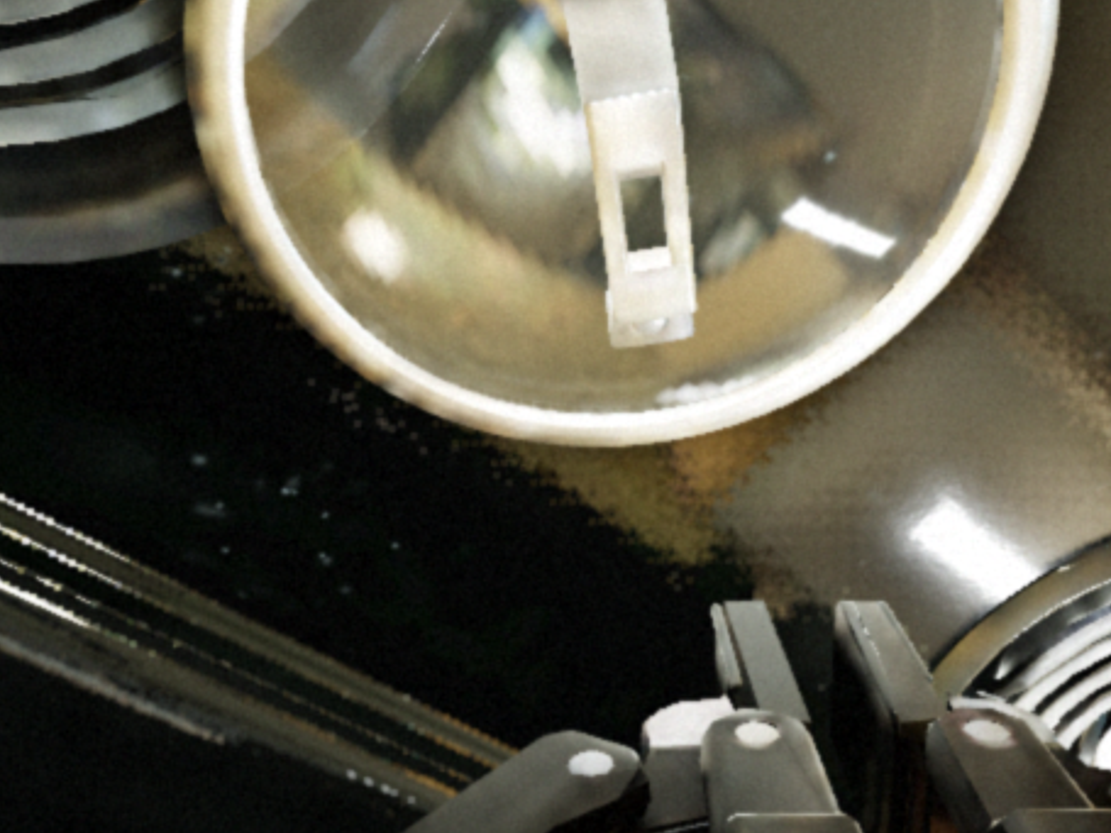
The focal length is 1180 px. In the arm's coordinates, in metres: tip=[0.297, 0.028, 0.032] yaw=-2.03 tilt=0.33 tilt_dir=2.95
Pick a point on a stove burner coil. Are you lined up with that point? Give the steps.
Stove burner coil: at (13, 59)
Spot straight below the gripper: (668, 300)
Error right in the picture ≈ -0.131 m
Error up in the picture ≈ 0.053 m
Picture right, in the arm's axes = (cos(yaw), sin(yaw)) = (cos(-2.03), sin(-2.03)) = (-0.443, -0.896)
Picture up, in the arm's axes = (-sin(yaw), cos(yaw)) = (0.896, -0.443)
Move = error right · picture right + error up · picture up = -0.131 · (-0.443, -0.896) + 0.053 · (0.896, -0.443) = (0.106, 0.094) m
Target = tip + move = (0.297, 0.028) + (0.106, 0.094) = (0.403, 0.122) m
Length of the move = √(0.106² + 0.094²) = 0.142 m
Lined up (within 0.02 m)? 0.142 ≥ 0.02, so no
